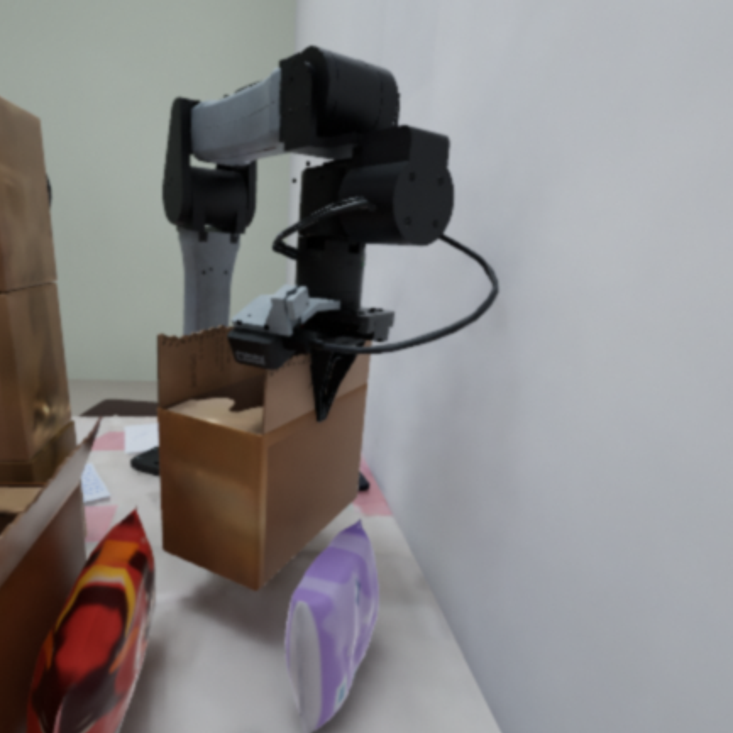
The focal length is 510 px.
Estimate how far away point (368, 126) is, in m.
0.381
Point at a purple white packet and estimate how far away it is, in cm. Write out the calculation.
Pixel: (337, 618)
Edge pixels: (300, 717), (360, 522)
Apparent size = sqrt((360 - 300)**2 + (717 - 522)**2) = 204 px
Actual size ~ 15.0 cm
Depth = focal length * actual size / apparent size = 510 * 15.0 / 204 = 37.5 cm
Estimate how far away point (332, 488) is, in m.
0.519
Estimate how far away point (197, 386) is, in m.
0.465
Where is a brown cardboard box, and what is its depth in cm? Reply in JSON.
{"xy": [261, 493], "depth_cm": 39.6}
